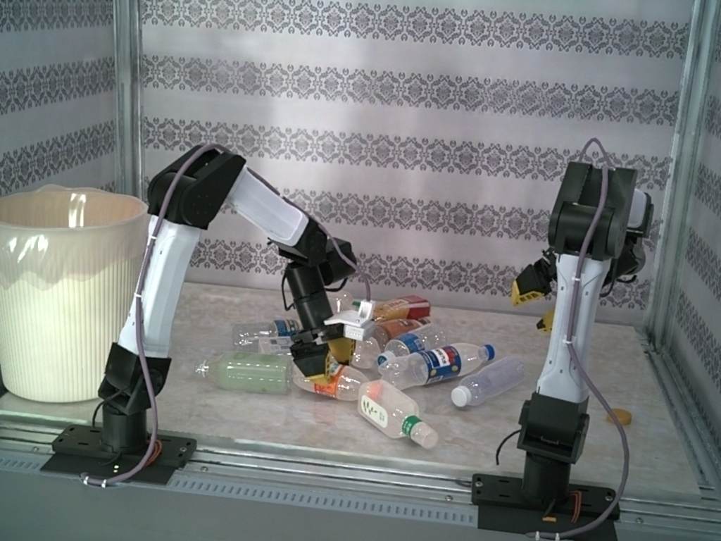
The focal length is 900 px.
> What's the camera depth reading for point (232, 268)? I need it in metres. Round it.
2.1
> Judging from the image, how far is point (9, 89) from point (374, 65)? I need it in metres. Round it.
0.7
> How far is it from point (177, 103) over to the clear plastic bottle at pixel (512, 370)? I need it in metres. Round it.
0.9
